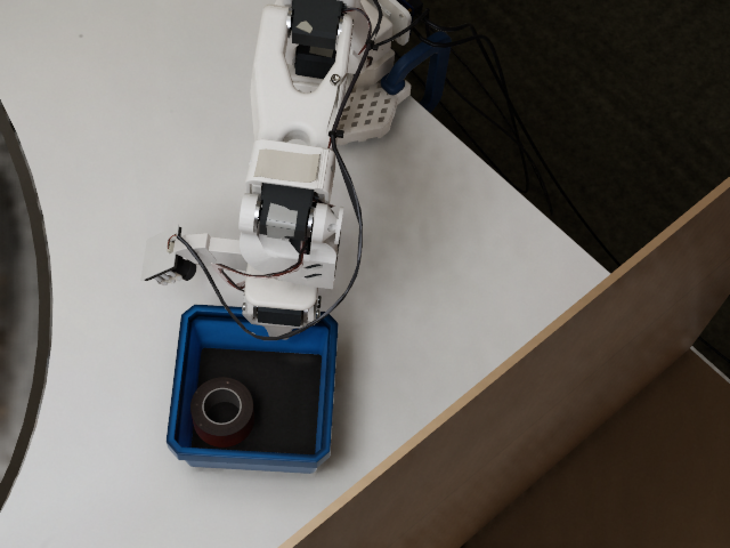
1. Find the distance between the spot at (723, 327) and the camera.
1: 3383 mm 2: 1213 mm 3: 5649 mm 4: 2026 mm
4
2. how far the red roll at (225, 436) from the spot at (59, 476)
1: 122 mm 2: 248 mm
1
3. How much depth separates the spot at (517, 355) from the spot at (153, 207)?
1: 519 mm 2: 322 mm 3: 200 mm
1
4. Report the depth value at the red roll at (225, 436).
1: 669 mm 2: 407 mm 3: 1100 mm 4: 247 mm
3
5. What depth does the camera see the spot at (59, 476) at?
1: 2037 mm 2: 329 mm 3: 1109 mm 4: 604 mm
3
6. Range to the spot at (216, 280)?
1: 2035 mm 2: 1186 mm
2
